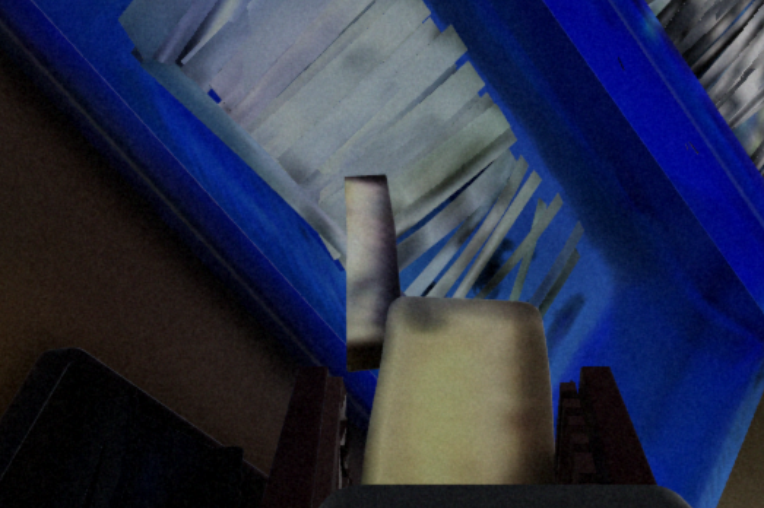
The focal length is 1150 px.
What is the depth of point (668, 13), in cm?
37.3
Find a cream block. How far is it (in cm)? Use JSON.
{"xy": [452, 402], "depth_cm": 17.2}
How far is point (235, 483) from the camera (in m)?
0.287
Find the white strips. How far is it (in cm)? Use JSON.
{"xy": [250, 25], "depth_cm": 33.6}
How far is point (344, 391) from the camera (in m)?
0.150
